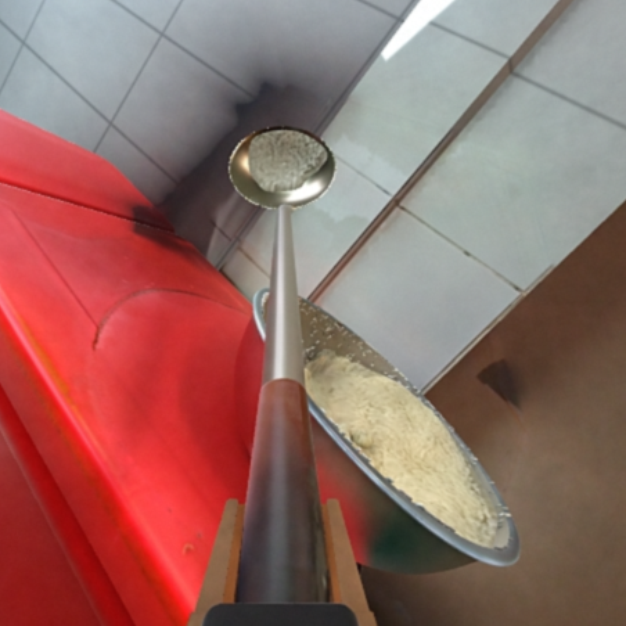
Fingertips to the large steel bowl at x=388, y=521, what's the distance? Tell me briefly.
=> I'd put it at 149 mm.
